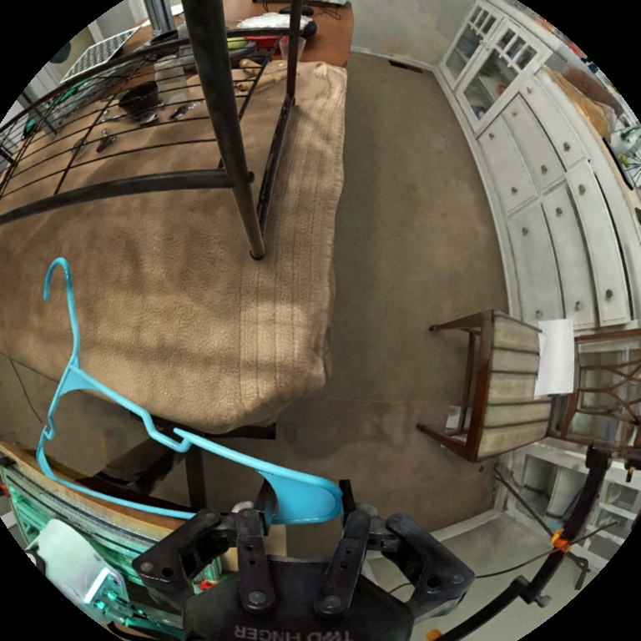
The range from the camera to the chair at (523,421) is 64 centimeters.
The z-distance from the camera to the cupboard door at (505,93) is 84 centimeters.
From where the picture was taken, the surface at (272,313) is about 27 centimeters away.
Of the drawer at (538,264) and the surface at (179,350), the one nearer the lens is the surface at (179,350).
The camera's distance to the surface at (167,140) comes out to 29 centimeters.
